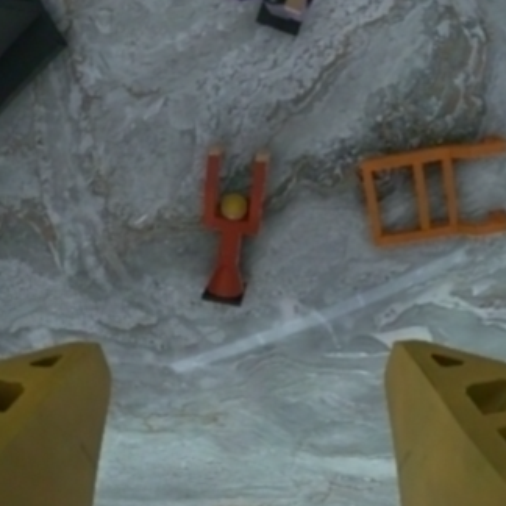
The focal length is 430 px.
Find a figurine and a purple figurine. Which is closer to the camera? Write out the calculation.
Figurine: at (227, 269), depth ≈ 20.4 cm
Purple figurine: at (291, 0), depth ≈ 10.9 cm
Depths: 10.9 < 20.4
Closer to the camera: purple figurine
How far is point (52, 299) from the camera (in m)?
0.243
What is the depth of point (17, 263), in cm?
23.8
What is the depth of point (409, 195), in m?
0.198
